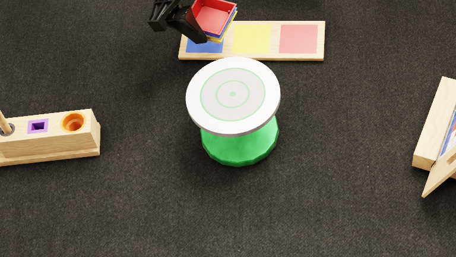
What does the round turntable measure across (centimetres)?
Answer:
around 11 cm
